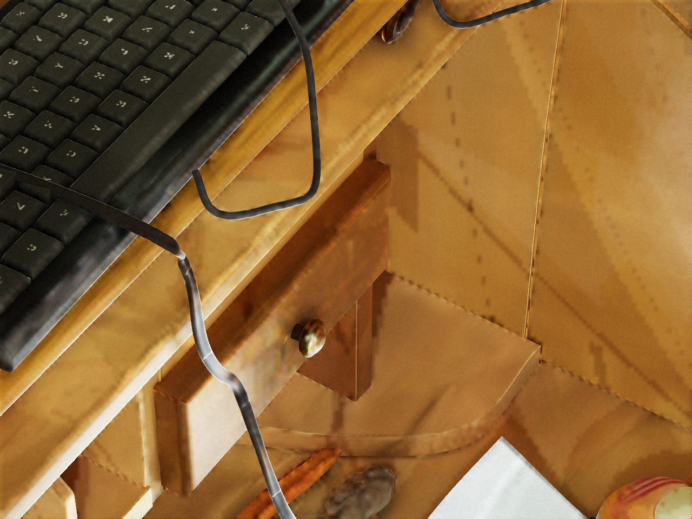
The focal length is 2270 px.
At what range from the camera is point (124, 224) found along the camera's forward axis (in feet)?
3.205

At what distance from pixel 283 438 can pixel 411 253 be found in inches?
6.21

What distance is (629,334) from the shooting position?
4.757 ft

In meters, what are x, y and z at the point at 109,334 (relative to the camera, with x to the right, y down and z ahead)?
(-0.107, 0.034, 1.030)

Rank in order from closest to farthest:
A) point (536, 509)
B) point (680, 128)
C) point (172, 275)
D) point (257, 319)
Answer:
point (172, 275), point (257, 319), point (680, 128), point (536, 509)

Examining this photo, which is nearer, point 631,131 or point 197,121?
point 197,121

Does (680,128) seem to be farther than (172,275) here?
Yes

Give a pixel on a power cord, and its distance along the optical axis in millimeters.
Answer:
(248, 417), 1115 millimeters

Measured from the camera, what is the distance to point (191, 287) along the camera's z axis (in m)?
1.011

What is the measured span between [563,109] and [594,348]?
19.6 centimetres

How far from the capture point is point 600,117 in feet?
4.397

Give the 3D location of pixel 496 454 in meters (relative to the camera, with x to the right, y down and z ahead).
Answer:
(0.093, 0.121, 1.409)

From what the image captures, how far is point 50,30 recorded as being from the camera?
106.5 centimetres

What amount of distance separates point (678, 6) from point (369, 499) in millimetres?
375

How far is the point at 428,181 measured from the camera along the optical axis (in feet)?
4.785

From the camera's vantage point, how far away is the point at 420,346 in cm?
149.6

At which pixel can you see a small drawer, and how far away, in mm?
(273, 321), 1241 mm

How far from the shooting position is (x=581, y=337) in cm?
147.9

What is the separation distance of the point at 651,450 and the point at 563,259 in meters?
0.140
